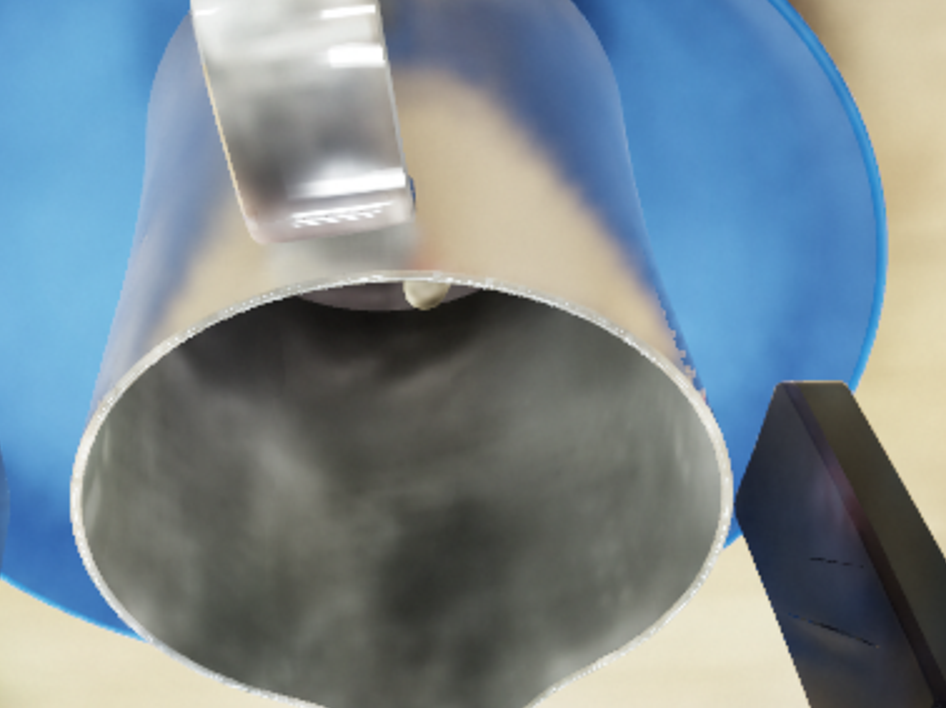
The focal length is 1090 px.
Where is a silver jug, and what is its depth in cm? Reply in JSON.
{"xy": [309, 534], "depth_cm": 15.4}
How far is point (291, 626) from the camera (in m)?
0.141
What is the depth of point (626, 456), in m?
0.141
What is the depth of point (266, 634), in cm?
13.9
